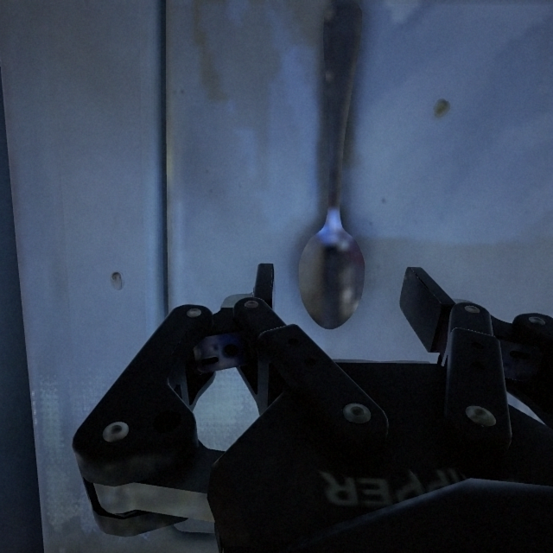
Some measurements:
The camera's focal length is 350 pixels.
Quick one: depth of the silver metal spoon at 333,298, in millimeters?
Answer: 193mm
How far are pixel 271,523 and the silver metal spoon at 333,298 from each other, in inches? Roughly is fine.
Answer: 6in
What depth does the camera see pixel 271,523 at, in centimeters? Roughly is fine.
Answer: 6cm
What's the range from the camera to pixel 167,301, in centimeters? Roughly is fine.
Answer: 22cm
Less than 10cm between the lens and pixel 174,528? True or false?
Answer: false
